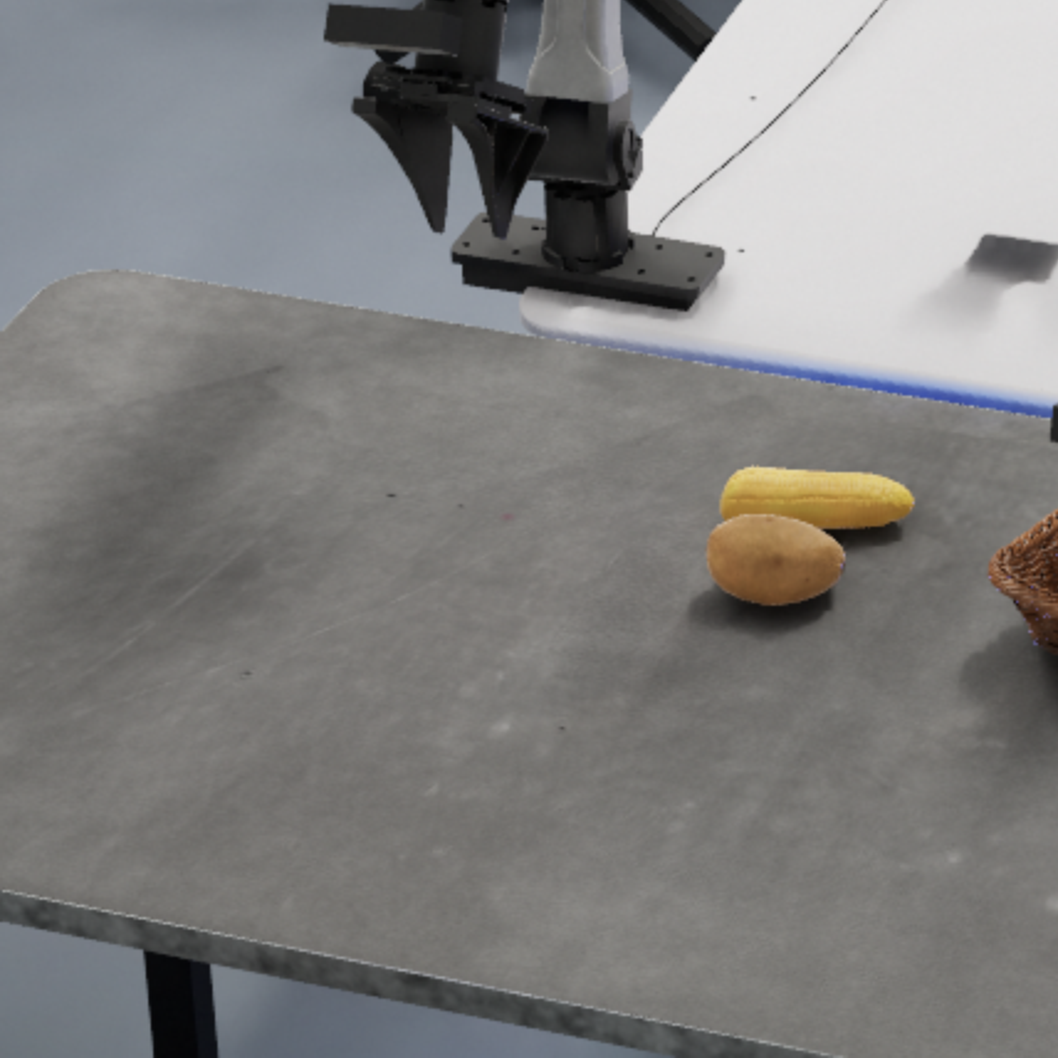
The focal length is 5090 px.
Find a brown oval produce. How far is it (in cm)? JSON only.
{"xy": [770, 577], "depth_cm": 343.2}
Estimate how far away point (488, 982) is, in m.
3.092
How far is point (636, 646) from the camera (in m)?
3.417
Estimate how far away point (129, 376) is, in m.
3.719
